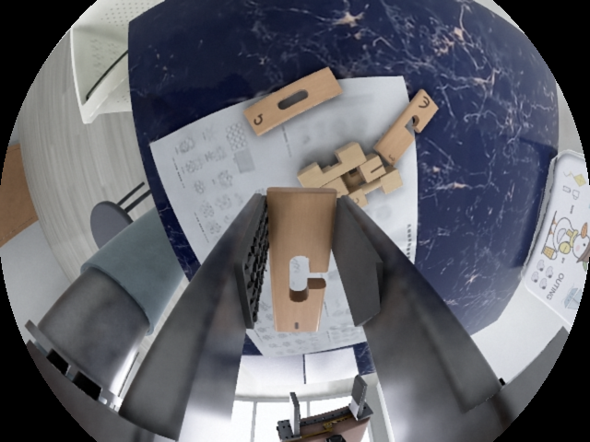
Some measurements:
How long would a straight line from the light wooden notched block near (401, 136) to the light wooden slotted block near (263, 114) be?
About 13.7cm.
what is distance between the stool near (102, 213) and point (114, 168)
About 61.7cm.
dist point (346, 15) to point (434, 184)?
About 21.9cm.
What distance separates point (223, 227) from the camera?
About 22.6cm.
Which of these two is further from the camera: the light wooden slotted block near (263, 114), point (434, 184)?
Point (434, 184).
